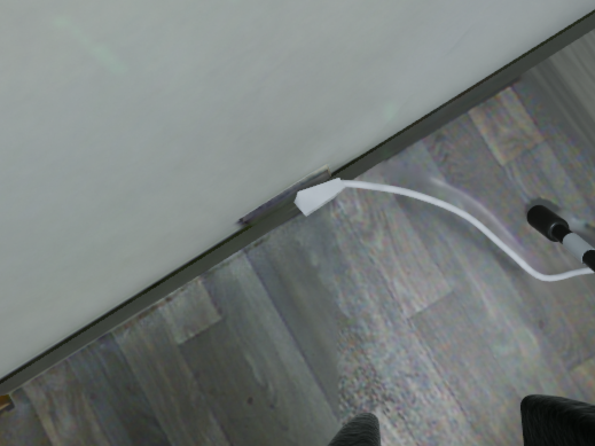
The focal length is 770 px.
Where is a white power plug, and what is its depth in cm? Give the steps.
Position in the image: (322, 190)
Endpoints: (298, 207), (340, 178)
Size in pixels = √((340 - 298)² + (207 - 178)²) = 51 px
Actual size ≈ 5.6 cm
Depth = focal length · actual size / size in pixels = 770 · 5.6 / 51 = 84.5 cm
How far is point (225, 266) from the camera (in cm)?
98.9
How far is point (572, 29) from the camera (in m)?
0.919
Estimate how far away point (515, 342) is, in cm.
94.0
